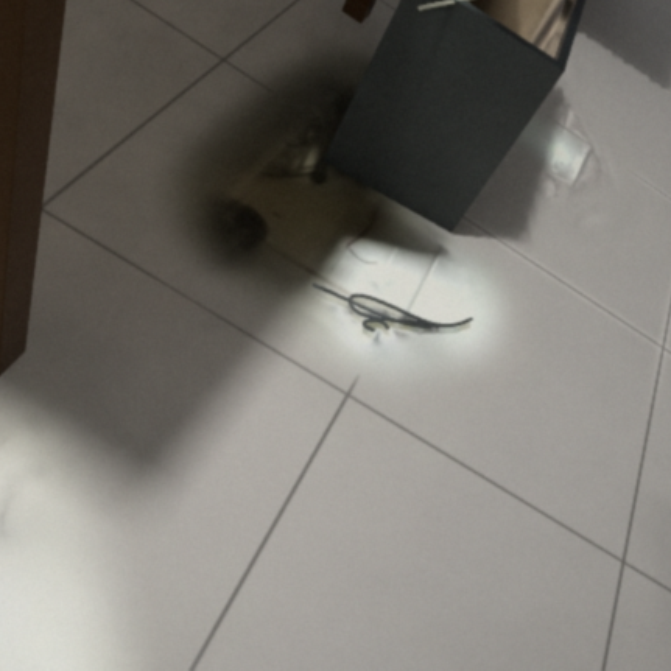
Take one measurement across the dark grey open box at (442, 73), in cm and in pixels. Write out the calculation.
True span ≈ 21.1 cm
Endpoints: (381, 39), (529, 122)
Span in the image = √((529 - 381)² + (122 - 39)²) = 170 px
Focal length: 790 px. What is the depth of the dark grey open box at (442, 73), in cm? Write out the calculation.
Distance = focal length · true span / span in the image = 790 · 21.1 / 170 = 98.1 cm
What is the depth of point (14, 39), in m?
0.47
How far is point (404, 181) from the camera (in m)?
1.12
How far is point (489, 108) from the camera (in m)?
1.01
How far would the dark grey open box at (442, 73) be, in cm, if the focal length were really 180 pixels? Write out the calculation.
Distance = focal length · true span / span in the image = 180 · 21.1 / 170 = 22.3 cm
